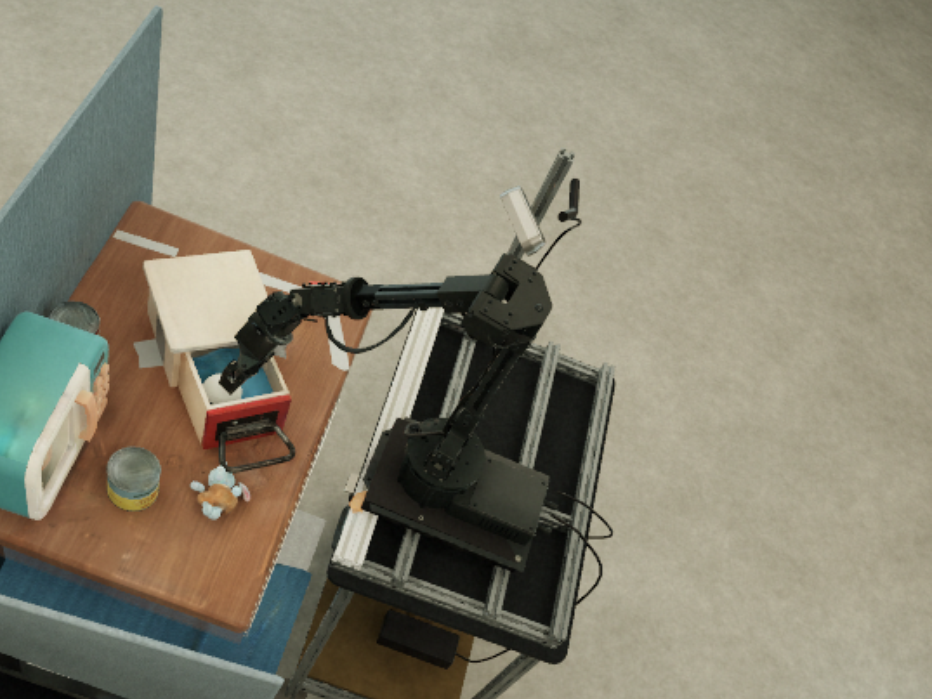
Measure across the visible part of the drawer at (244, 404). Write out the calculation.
Actual size ≈ 13.6 cm
Endpoints: (191, 416), (289, 395)
Size in the image = √((289 - 191)² + (416 - 395)²) = 100 px
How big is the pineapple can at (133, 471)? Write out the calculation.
Actual size ≈ 8.0 cm
Endpoints: (133, 447), (133, 511)
Size in the image = 511 - 447 = 64 px
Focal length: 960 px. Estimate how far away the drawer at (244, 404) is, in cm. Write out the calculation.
Depth = focal length × actual size / size in the image = 960 × 13.6 / 100 = 130.6 cm
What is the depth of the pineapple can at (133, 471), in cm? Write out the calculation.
Depth = focal length × actual size / size in the image = 960 × 8.0 / 64 = 120.0 cm
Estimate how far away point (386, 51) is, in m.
2.829
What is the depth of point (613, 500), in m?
2.241
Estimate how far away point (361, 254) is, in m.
2.421
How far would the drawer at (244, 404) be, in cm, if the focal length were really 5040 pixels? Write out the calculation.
Depth = focal length × actual size / size in the image = 5040 × 13.6 / 100 = 685.4 cm
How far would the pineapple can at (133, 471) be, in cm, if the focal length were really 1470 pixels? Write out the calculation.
Depth = focal length × actual size / size in the image = 1470 × 8.0 / 64 = 183.8 cm
